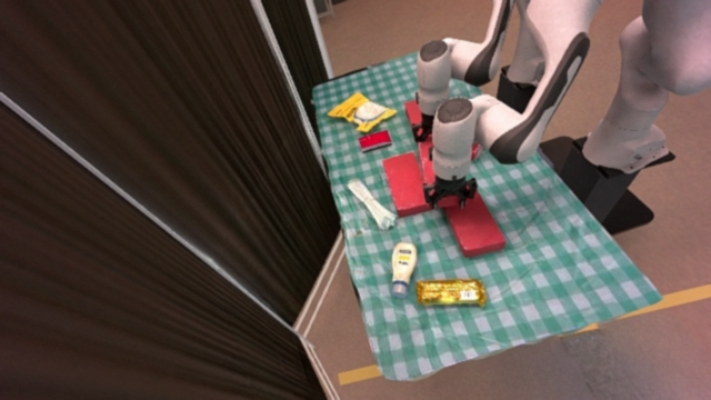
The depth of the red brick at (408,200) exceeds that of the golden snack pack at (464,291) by 21 cm.
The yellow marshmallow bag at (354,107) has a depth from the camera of 137 cm.
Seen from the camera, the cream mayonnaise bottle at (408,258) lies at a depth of 89 cm.
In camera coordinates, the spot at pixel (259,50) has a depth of 90 cm.
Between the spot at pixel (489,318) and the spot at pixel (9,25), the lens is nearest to the spot at pixel (9,25).
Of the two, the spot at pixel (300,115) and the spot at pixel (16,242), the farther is the spot at pixel (300,115).
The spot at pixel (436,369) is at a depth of 75 cm.
